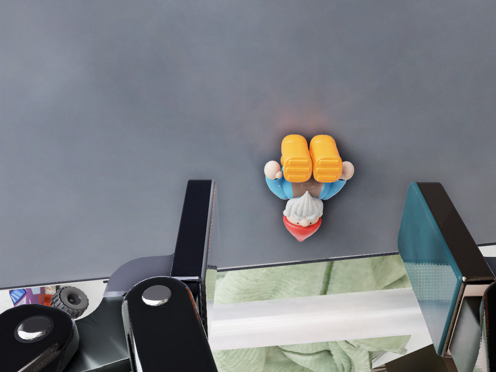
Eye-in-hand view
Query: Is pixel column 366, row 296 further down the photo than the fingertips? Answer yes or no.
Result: Yes.
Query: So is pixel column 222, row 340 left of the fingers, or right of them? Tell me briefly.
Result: Left, as far as I can tell.
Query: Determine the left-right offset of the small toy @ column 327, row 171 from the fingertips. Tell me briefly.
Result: About 5 millimeters to the right.
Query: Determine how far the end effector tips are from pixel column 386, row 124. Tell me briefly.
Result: Around 35 millimeters to pixel column 386, row 124.
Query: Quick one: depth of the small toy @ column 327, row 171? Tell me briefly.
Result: About 136 millimeters from the camera.
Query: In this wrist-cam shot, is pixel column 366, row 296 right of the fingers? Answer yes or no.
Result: Yes
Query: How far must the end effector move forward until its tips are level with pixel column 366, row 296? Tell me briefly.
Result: Approx. 33 millimeters.
